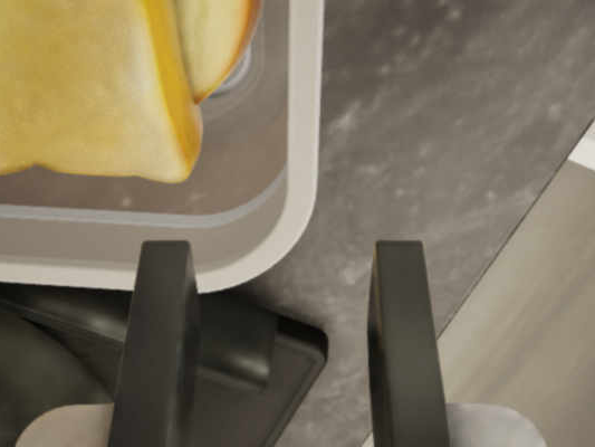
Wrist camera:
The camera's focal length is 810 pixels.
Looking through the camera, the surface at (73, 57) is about 18 cm away.
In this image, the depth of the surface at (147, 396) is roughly 10 cm.
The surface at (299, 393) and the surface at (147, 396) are 19 cm apart.
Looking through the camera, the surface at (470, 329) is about 143 cm away.
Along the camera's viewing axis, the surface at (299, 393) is 29 cm out.
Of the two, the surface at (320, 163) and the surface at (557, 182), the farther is the surface at (557, 182).
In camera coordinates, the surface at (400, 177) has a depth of 24 cm.
